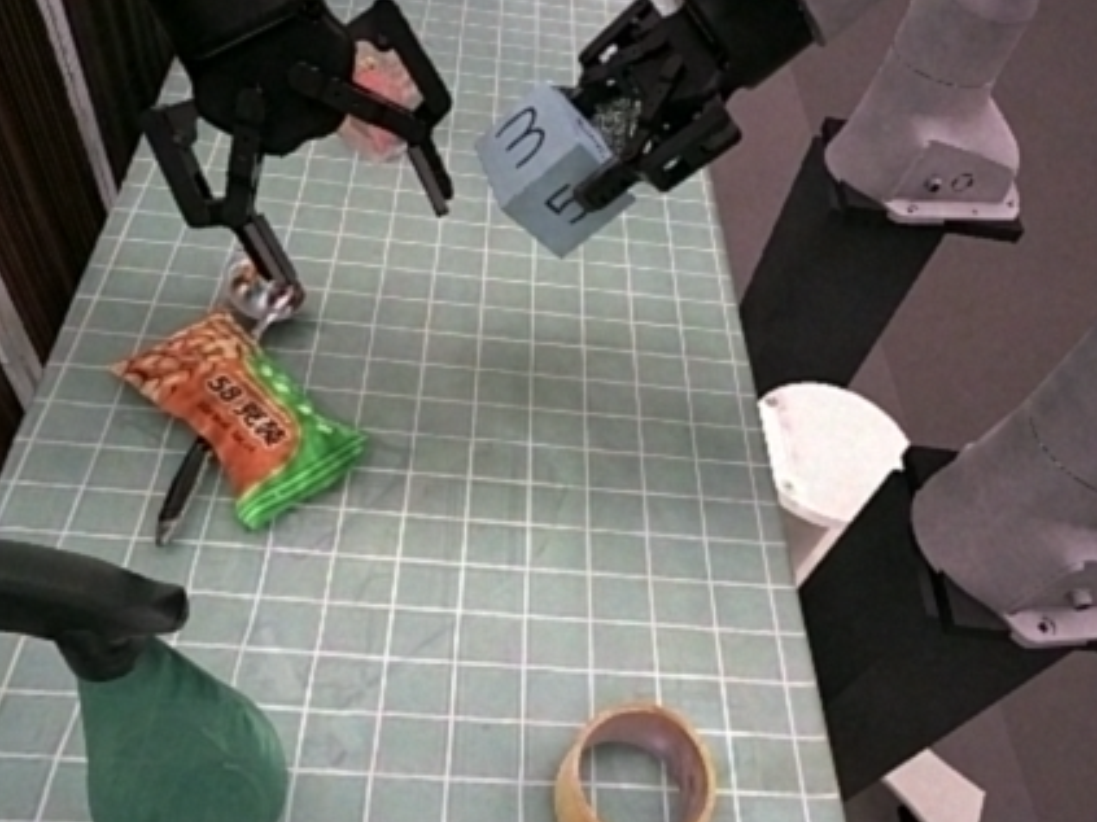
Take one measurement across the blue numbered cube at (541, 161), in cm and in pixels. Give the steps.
Physical span ≈ 9.5 cm
Edges: (503, 118), (600, 227)
Span in pixels = √((600 − 503)² + (227 − 118)²) = 146 px
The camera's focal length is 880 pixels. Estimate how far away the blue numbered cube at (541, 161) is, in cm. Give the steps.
Depth = focal length × physical span / span in pixels = 880 × 9.5 / 146 = 57.3 cm
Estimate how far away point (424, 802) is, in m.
0.55
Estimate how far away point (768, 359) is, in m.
1.19
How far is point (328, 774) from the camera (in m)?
0.55
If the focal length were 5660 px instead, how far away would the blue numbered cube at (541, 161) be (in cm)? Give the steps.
Depth = focal length × physical span / span in pixels = 5660 × 9.5 / 146 = 368.3 cm
